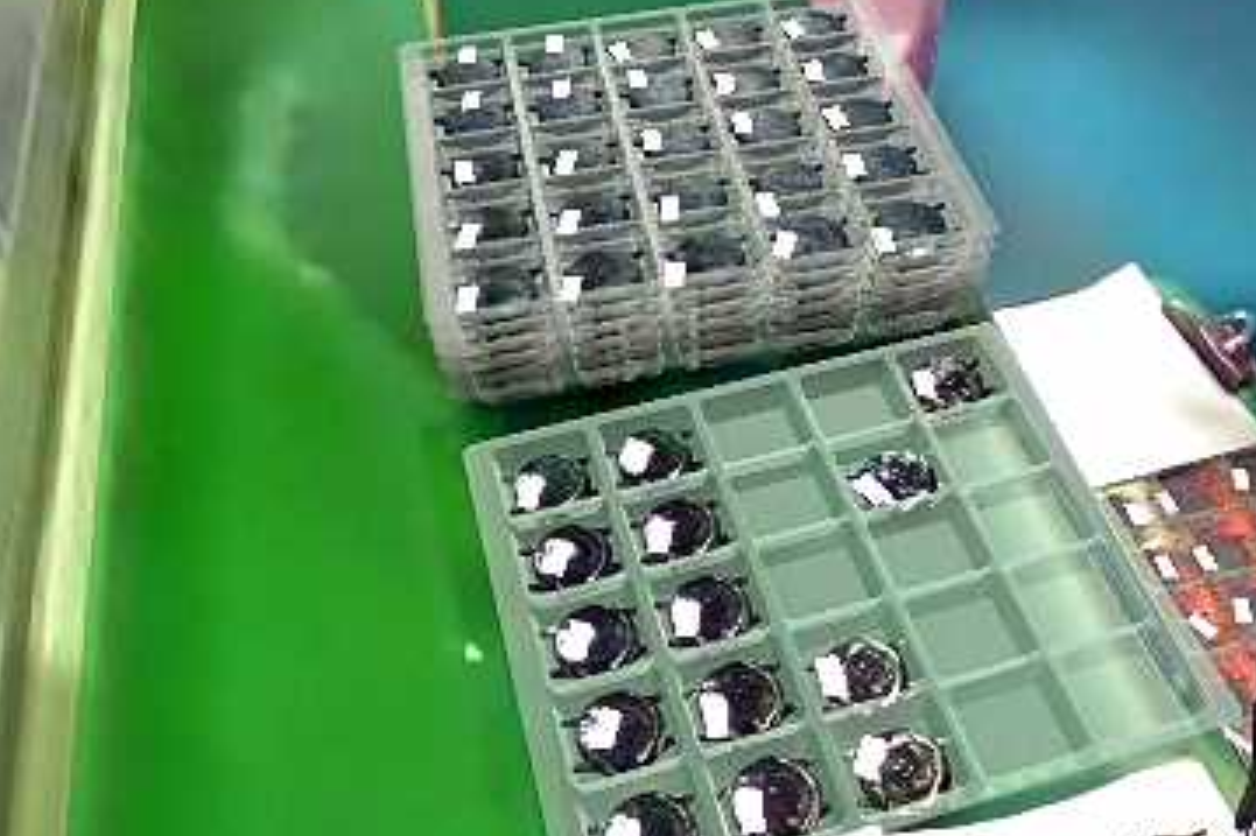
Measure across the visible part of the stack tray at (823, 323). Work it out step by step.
Real size ≈ 33.3 cm
Opposite edges: (444, 383), (978, 297)
Size in the image = √((978 - 444)² + (383 - 297)²) = 541 px
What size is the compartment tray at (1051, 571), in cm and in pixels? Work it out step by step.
Real size ≈ 33.7 cm
Opposite edges: (514, 688), (1130, 535)
Size in the image = √((1130 - 514)² + (688 - 535)²) = 635 px
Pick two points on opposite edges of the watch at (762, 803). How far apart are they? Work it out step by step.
Real size ≈ 4.4 cm
Opposite edges: (731, 815), (818, 784)
Size in the image = √((818 - 731)² + (815 - 784)²) = 92 px
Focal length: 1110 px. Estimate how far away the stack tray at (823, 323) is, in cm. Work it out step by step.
Distance from the camera = focal length · real size / size in the image = 1110 · 33.3 / 541 = 68.3 cm
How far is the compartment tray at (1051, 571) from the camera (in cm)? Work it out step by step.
Distance from the camera = focal length · real size / size in the image = 1110 · 33.7 / 635 = 58.9 cm
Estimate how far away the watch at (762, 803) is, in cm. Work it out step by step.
Distance from the camera = focal length · real size / size in the image = 1110 · 4.4 / 92 = 53.1 cm
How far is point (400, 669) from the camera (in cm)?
59.1
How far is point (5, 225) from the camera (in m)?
0.742
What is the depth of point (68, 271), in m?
0.763
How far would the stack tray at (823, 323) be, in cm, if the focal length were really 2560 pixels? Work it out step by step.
Distance from the camera = focal length · real size / size in the image = 2560 · 33.3 / 541 = 157.6 cm
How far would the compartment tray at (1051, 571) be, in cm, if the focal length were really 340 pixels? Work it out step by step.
Distance from the camera = focal length · real size / size in the image = 340 · 33.7 / 635 = 18.0 cm
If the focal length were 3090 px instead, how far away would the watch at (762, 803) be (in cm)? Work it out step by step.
Distance from the camera = focal length · real size / size in the image = 3090 · 4.4 / 92 = 147.8 cm
